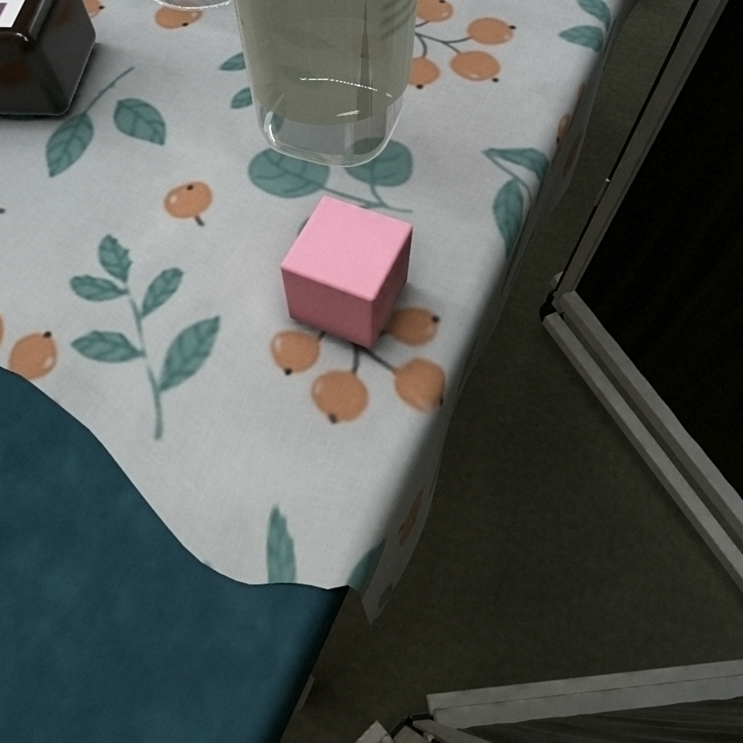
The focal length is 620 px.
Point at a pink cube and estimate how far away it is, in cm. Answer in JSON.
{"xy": [336, 245], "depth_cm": 20.2}
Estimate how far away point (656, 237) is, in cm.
74.8
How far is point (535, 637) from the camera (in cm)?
83.1
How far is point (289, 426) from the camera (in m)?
0.208
